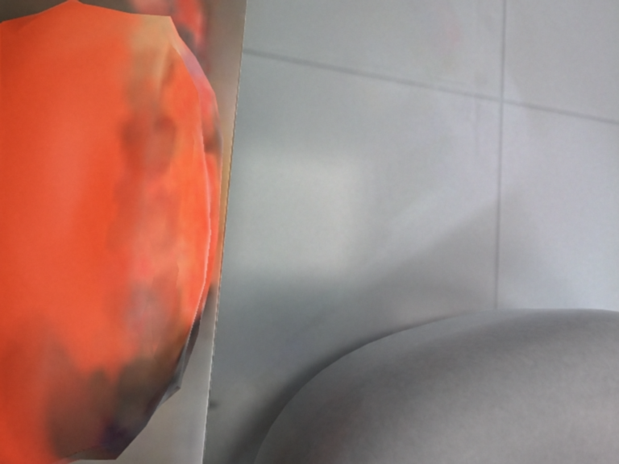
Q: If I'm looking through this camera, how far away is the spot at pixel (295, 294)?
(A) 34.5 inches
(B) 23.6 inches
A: B
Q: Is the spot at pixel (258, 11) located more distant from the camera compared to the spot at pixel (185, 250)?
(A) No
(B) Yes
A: B
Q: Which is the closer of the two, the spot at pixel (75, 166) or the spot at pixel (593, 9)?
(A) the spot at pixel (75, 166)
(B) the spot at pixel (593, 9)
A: A
